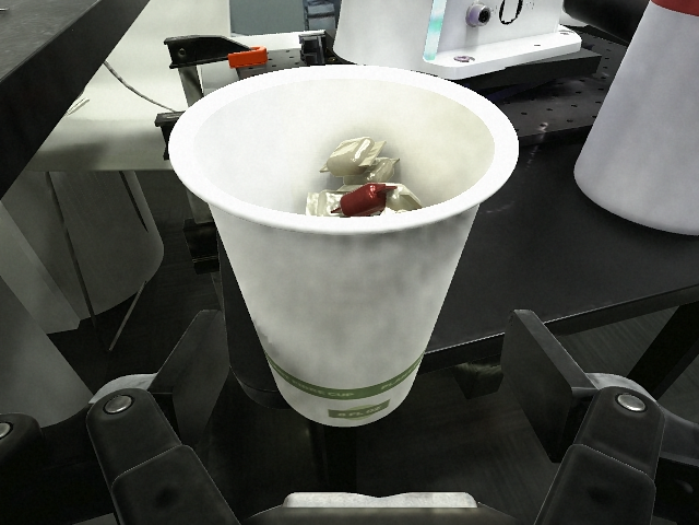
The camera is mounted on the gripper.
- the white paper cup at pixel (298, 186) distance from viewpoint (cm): 16.2
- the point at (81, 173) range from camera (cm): 116.6
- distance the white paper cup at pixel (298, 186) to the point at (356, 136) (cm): 2.9
